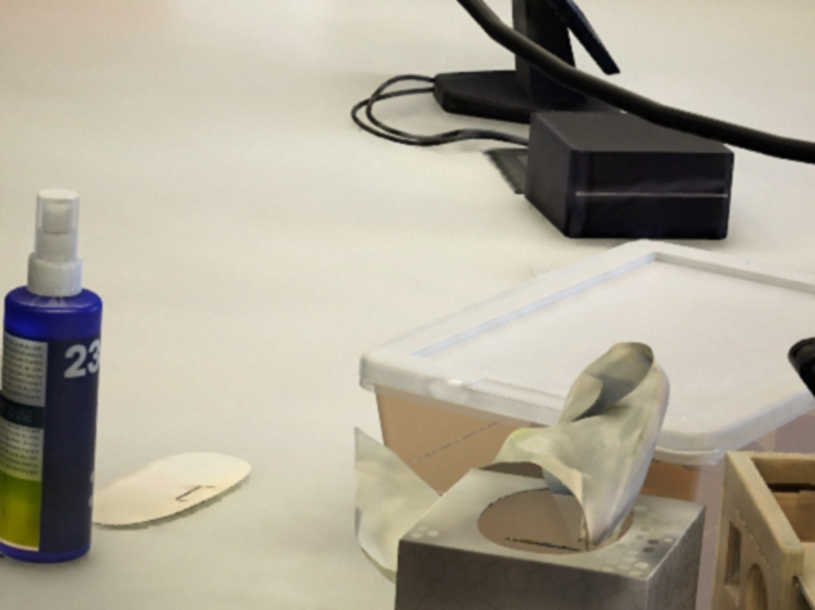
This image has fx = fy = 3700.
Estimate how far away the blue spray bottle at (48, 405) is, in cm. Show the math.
Physical size ≈ 14.1 cm
Edges: (42, 564), (53, 296)
Apparent size = sqrt((53 - 42)^2 + (564 - 296)^2) = 268 px
Depth = focal length * physical size / apparent size = 3700 * 14.1 / 268 = 194.7 cm
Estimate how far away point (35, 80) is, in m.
3.017
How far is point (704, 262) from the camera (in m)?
2.126
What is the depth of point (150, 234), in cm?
256.9
